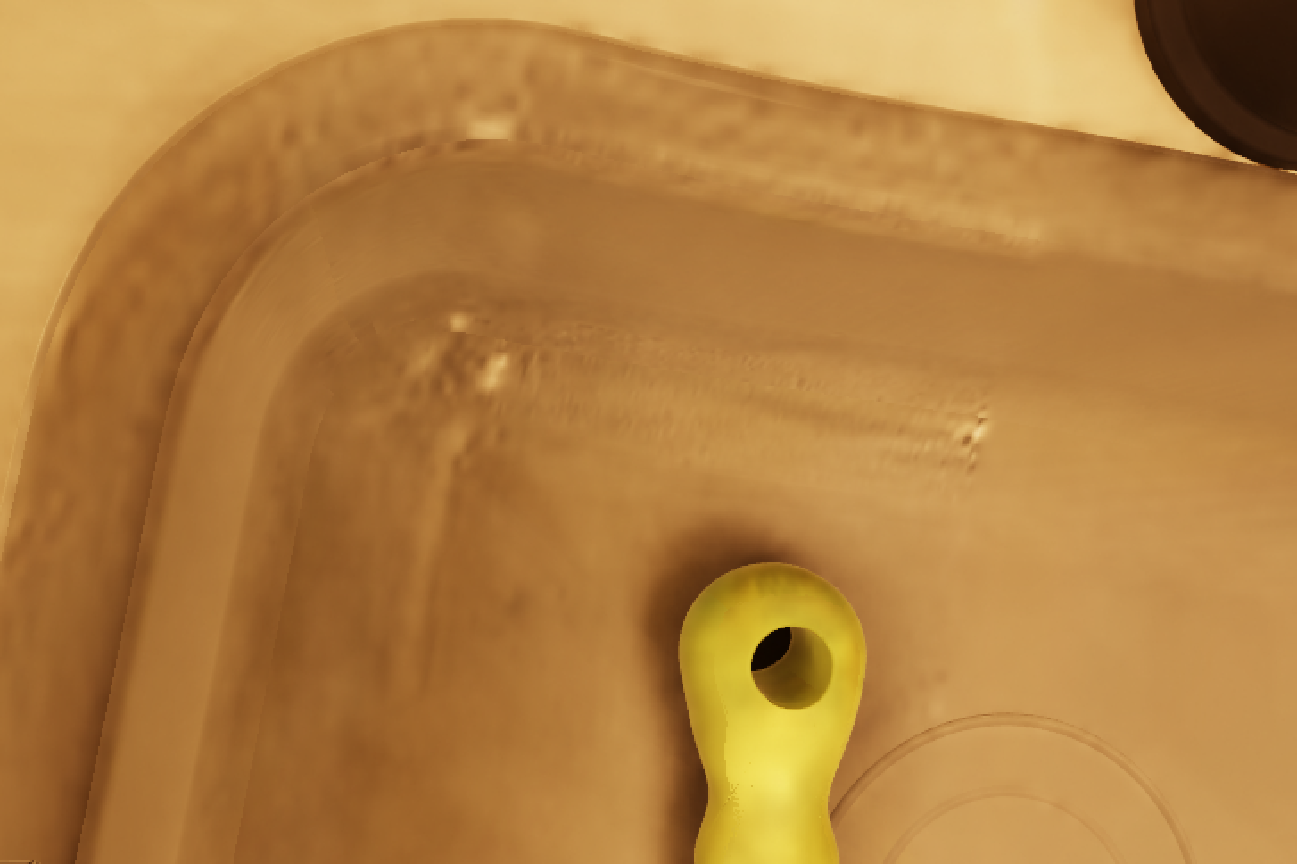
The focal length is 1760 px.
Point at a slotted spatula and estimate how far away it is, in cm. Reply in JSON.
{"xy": [787, 832], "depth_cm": 21.2}
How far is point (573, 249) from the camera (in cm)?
19.3
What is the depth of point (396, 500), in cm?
22.4
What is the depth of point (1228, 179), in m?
0.176
